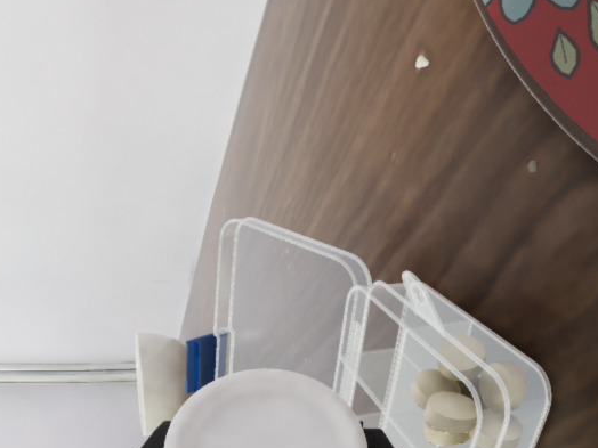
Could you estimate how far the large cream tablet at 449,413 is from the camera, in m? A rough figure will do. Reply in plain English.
Close to 0.10 metres.
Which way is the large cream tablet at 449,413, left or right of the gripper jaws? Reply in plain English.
It's right for the large cream tablet at 449,413.
